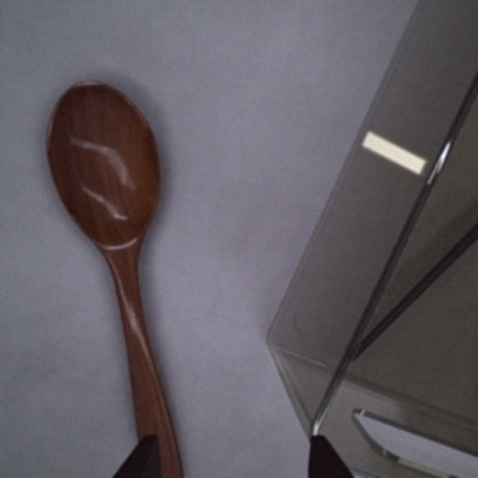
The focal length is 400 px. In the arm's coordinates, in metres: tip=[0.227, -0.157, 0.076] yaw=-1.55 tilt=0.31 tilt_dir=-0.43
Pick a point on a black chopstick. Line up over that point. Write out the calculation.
Black chopstick: pixel (371, 337)
Spot straight below the gripper: (209, 323)
Gap right in the picture: about 0.071 m
Gap up in the picture: about -0.003 m
Picture right, in the arm's axes = (cos(yaw), sin(yaw)) = (cos(-1.55), sin(-1.55)) = (0.021, -1.000)
Picture up, in the arm's axes = (-sin(yaw), cos(yaw)) = (1.000, 0.021)
Move = gap right * picture right + gap up * picture up = 0.071 * (0.021, -1.000) + (-0.003) * (1.000, 0.021) = (-0.002, -0.071) m
Goal = tip + move = (0.227, -0.157) + (-0.002, -0.071) = (0.225, -0.228) m
Distance to move = sqrt((-0.002)^2 + (-0.071)^2) = 0.071 m
Lined up before moving (within 0.02 m)? 0.071 >= 0.02, so no
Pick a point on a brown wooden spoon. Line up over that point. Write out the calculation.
Brown wooden spoon: pixel (116, 177)
Spot straight below the gripper: (209, 323)
Gap right in the picture: about -0.039 m
Gap up in the picture: about 0.068 m
Picture right, in the arm's axes = (cos(yaw), sin(yaw)) = (cos(-1.55), sin(-1.55)) = (0.021, -1.000)
Picture up, in the arm's axes = (-sin(yaw), cos(yaw)) = (1.000, 0.021)
Move = gap right * picture right + gap up * picture up = -0.039 * (0.021, -1.000) + 0.068 * (1.000, 0.021) = (0.067, 0.040) m
Goal = tip + move = (0.227, -0.157) + (0.067, 0.040) = (0.294, -0.117) m
Distance to move = sqrt(0.067^2 + 0.040^2) = 0.078 m
Lined up before moving (within 0.02 m)? 0.078 >= 0.02, so no
